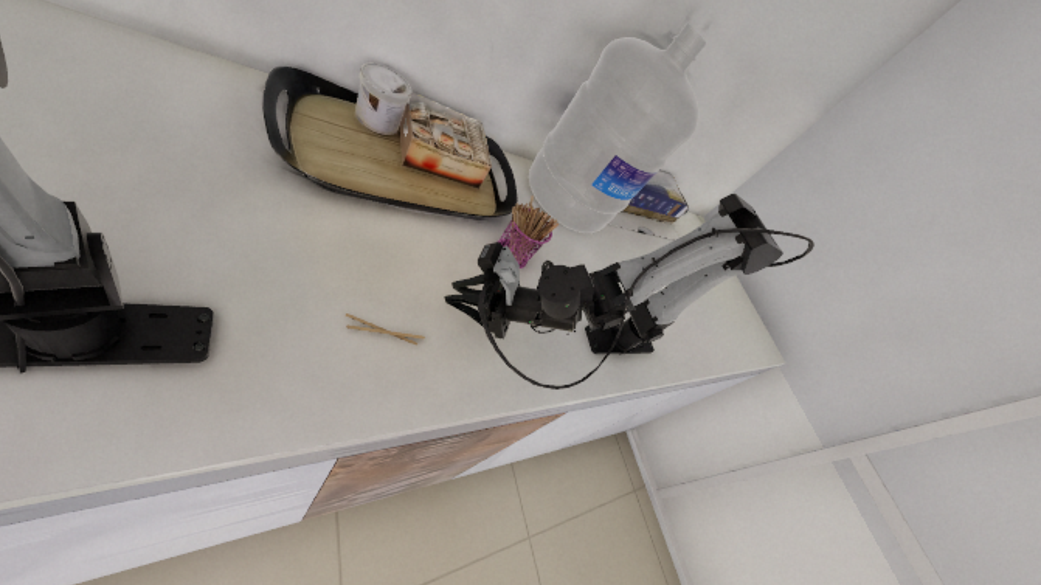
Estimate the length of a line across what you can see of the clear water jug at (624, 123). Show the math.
Physical size ≈ 24.9 cm
Edges: (577, 93), (671, 154)
Size in pixels = sqrt((671 - 577)^2 + (154 - 93)^2) = 112 px
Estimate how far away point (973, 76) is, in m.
1.012
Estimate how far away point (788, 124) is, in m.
1.269
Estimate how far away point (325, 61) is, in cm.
69.7
